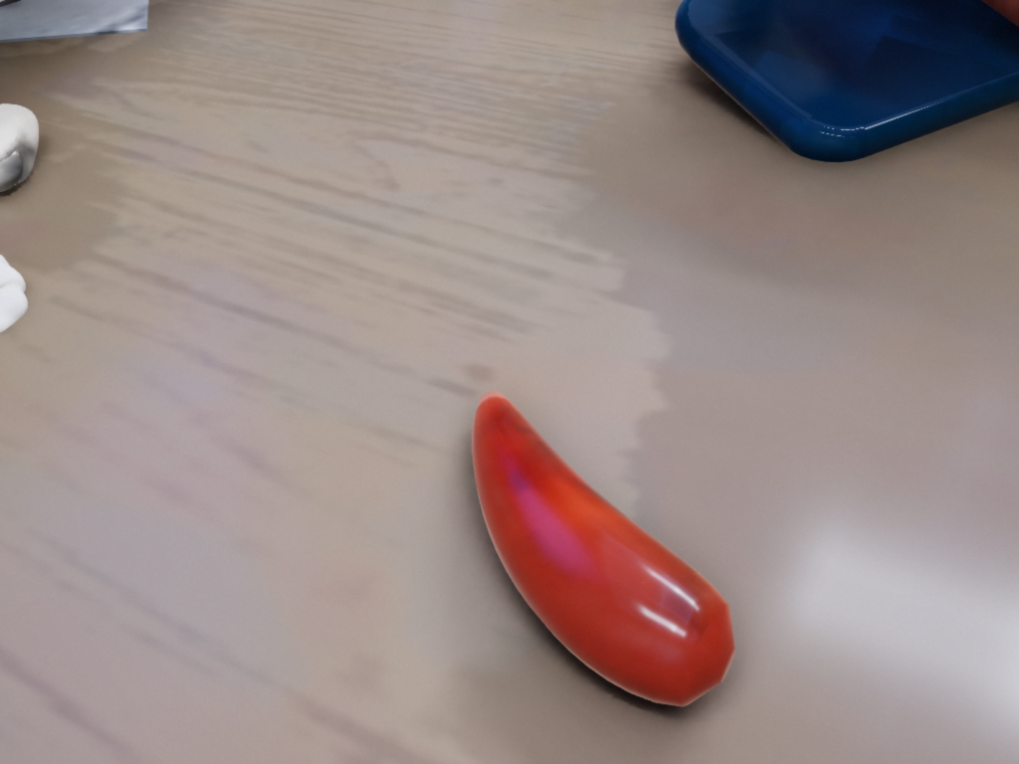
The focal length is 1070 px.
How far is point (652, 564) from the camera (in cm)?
18.6
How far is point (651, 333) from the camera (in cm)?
27.9
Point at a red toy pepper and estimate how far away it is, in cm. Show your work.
Location: (633, 610)
Opposite edges: (535, 612), (624, 514)
Size in pixels = √((624 - 535)² + (612 - 514)²) = 132 px
Physical size ≈ 2.4 cm
Depth = focal length · physical size / size in pixels = 1070 · 2.4 / 132 = 19.5 cm
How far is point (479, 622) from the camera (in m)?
0.211
